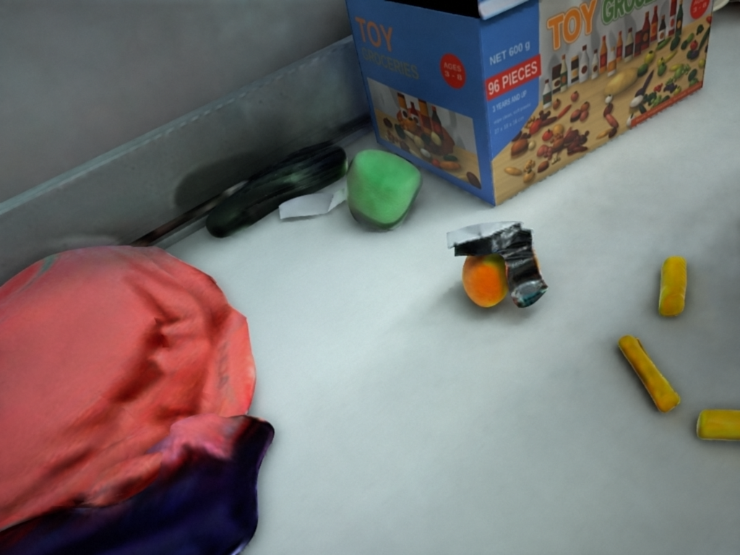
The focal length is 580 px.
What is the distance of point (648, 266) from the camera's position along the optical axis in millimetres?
421

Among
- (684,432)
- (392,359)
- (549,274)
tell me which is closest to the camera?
(684,432)

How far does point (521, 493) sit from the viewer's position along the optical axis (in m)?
0.31

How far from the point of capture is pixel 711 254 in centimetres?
41.7

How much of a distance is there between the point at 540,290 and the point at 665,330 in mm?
82

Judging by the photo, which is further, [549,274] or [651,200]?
[651,200]

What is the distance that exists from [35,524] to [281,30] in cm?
48.2

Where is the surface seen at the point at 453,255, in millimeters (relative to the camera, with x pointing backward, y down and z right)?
(-477, -18, 69)

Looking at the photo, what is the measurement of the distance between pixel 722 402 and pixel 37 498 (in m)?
0.40

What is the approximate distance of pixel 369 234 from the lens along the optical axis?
0.53 metres

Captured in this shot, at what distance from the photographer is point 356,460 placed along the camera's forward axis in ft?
1.14

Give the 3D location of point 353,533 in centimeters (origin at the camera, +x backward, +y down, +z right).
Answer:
(-31.4, 13.9, -0.9)

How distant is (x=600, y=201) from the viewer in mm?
491

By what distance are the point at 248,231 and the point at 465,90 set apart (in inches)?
9.64

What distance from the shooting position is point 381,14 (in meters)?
0.52

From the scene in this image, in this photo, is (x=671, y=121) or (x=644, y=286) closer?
(x=644, y=286)

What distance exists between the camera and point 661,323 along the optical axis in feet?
1.24

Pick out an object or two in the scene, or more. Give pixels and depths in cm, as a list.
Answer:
- yellow toy fry [670,276]: 39.5 cm
- coral red cloth [136,311]: 46.5 cm
- long dark cylinder [311,170]: 61.1 cm
- green rounded toy [392,178]: 50.0 cm
- orange toy fruit [488,258]: 40.2 cm
